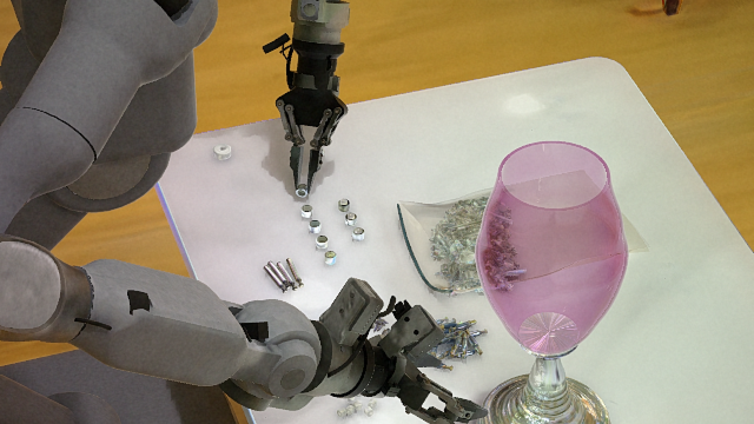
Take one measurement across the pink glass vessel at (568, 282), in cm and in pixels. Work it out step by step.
Actual size ~ 15.2 cm
Opposite edges: (480, 282), (621, 282)
Size in pixels = 621 - 480 = 141 px
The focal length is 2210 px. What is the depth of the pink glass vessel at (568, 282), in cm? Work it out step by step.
Depth = focal length * actual size / size in pixels = 2210 * 15.2 / 141 = 238.2 cm
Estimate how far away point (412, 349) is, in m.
2.270
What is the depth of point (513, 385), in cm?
260.4
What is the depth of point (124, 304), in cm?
200.6
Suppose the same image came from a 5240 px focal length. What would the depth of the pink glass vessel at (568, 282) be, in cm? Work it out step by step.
Depth = focal length * actual size / size in pixels = 5240 * 15.2 / 141 = 564.9 cm
